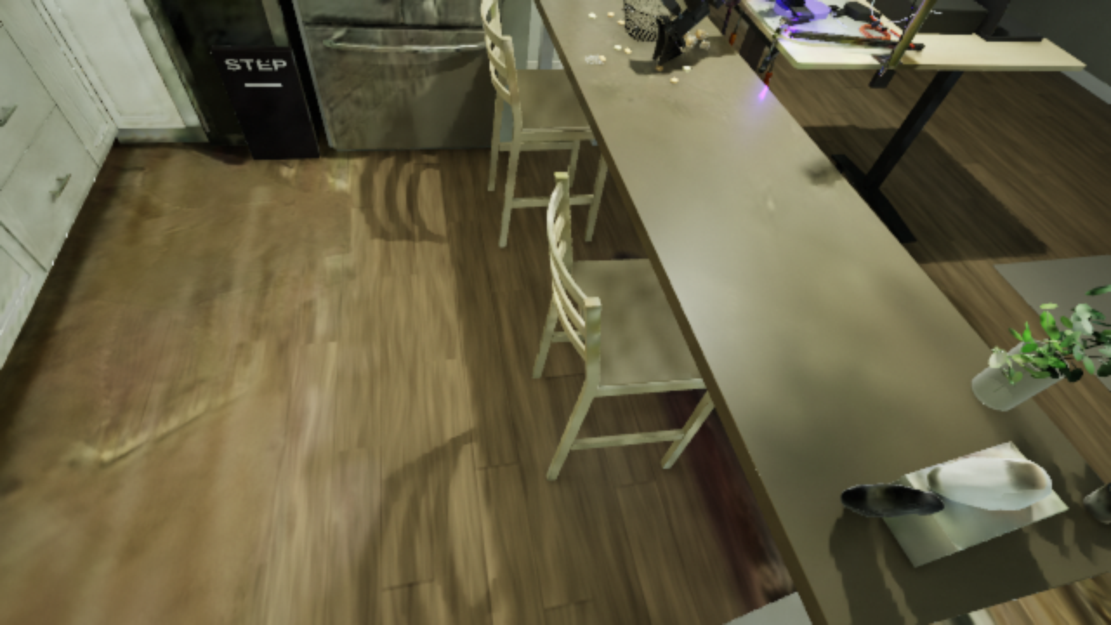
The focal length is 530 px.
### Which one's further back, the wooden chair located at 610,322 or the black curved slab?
Looks like the wooden chair.

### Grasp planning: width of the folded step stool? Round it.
About 13 in.

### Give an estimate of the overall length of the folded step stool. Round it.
21 in.

